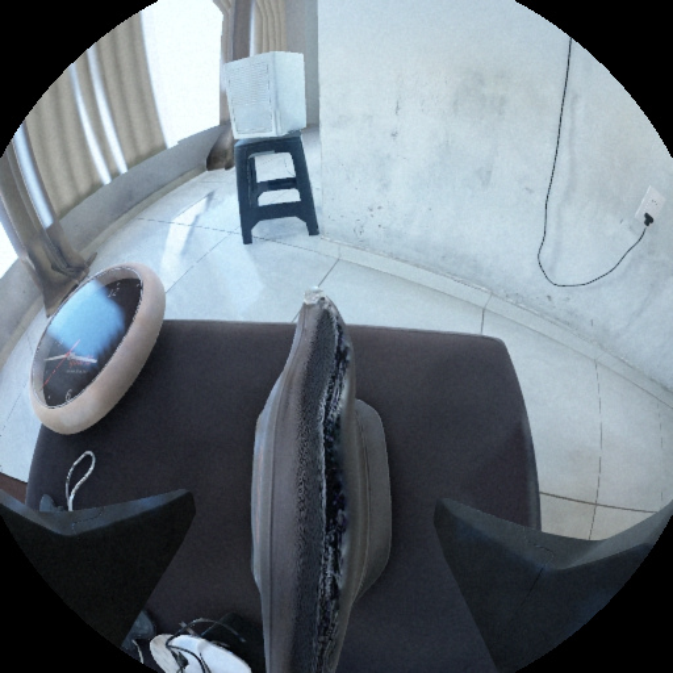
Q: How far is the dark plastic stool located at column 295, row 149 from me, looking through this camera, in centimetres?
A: 83.7 cm
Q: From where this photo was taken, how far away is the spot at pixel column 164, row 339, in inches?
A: 9.7 in
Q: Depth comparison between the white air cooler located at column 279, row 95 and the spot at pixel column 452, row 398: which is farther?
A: the white air cooler located at column 279, row 95
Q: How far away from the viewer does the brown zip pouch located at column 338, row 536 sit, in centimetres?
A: 6.2 cm
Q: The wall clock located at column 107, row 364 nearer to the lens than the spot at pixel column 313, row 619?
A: no
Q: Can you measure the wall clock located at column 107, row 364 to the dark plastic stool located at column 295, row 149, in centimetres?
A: 100.7 cm
